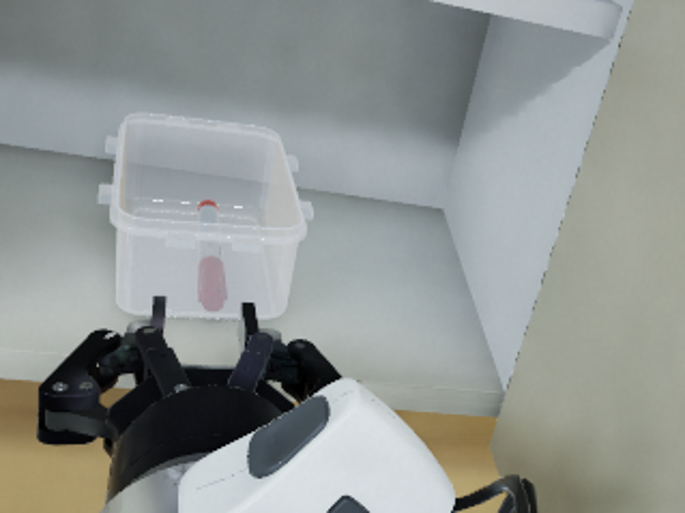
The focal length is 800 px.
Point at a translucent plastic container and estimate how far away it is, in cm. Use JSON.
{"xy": [144, 144], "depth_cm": 62.8}
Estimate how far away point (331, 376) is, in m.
0.390
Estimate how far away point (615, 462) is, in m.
0.382
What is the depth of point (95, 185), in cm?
66.5
